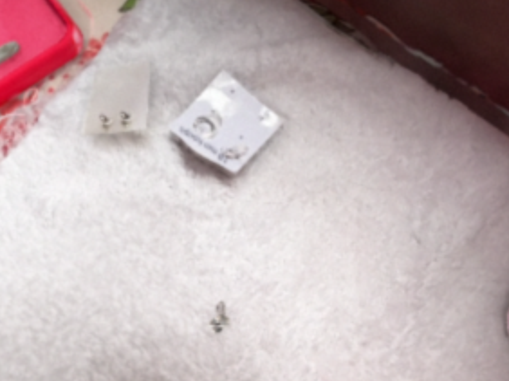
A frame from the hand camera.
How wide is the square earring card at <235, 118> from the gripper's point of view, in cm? 3.9 centimeters
